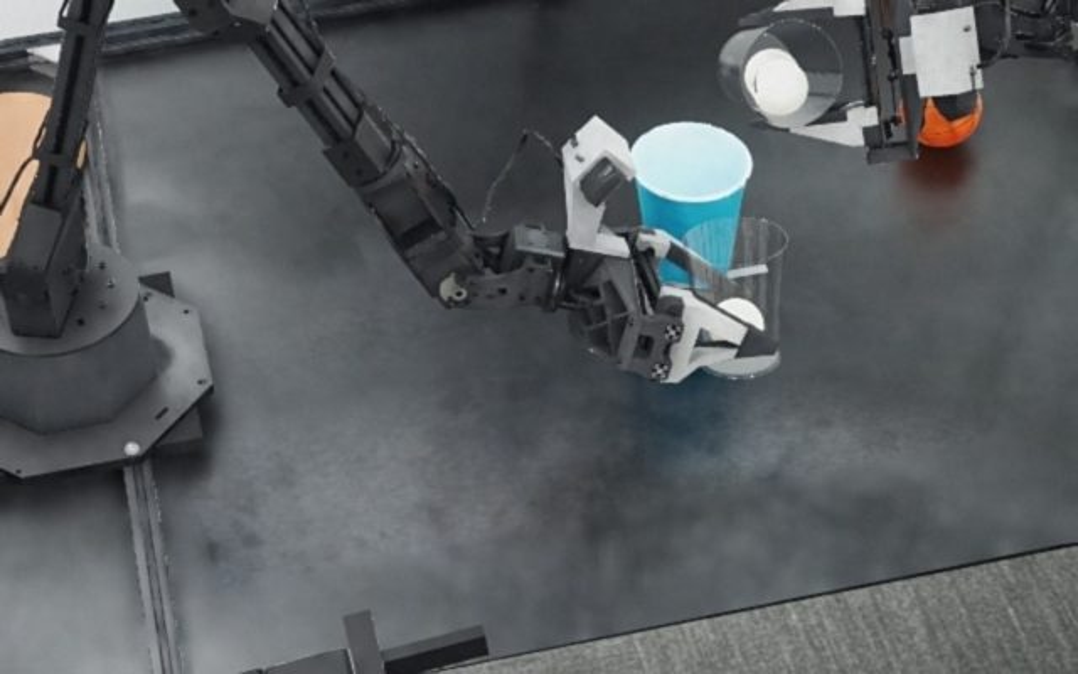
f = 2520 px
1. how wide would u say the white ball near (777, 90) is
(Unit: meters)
0.04 m.
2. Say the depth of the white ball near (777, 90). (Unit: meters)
1.77 m.
